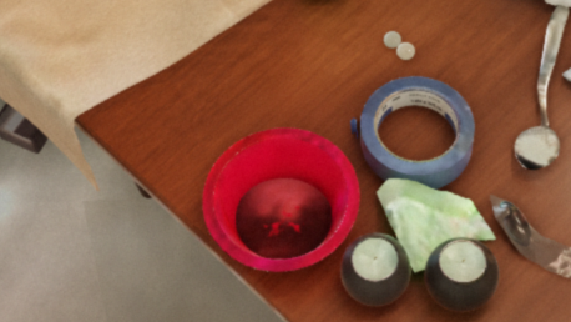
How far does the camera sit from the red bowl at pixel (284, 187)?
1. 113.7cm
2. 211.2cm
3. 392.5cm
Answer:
1
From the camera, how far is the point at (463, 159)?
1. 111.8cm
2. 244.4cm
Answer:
1
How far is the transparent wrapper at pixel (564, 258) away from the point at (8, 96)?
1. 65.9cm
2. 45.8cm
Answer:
1
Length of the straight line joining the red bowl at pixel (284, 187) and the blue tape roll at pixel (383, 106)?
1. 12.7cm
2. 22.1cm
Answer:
1
